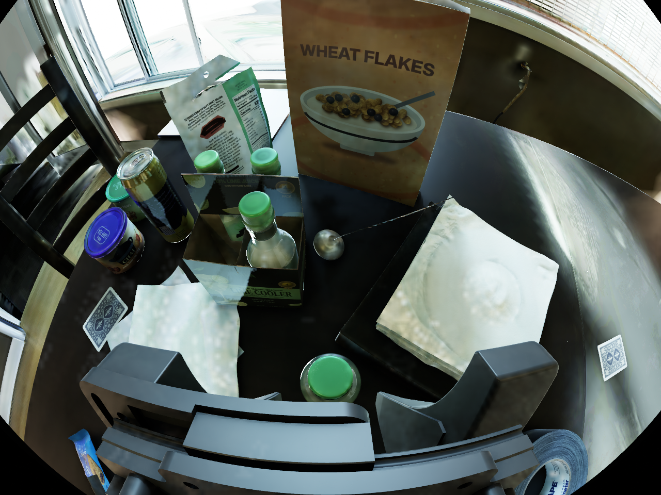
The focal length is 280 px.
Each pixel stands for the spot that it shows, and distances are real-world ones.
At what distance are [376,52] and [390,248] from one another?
0.809 feet

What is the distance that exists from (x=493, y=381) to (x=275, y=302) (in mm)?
284

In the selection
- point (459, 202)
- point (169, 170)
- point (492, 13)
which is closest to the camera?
point (459, 202)

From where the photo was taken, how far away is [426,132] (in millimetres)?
288

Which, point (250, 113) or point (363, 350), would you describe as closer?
point (363, 350)

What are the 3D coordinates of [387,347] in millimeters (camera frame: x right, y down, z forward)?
(59, 103, 266)

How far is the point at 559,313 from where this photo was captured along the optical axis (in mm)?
309

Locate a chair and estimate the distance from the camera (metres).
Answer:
(79,115), 0.486 metres

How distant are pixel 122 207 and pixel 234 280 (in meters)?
0.287

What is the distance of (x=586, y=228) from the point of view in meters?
0.392

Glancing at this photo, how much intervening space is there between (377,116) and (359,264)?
188 millimetres

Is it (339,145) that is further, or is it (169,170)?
(169,170)

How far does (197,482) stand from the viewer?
25 millimetres

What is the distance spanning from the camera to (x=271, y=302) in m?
0.307

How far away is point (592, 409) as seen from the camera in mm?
225

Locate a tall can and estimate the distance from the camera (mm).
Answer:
[170,207], 320 mm

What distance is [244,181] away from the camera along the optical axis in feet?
0.714

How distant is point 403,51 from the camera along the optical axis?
0.217 m

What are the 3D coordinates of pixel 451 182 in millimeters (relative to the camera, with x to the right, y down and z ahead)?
(209, -112, 436)
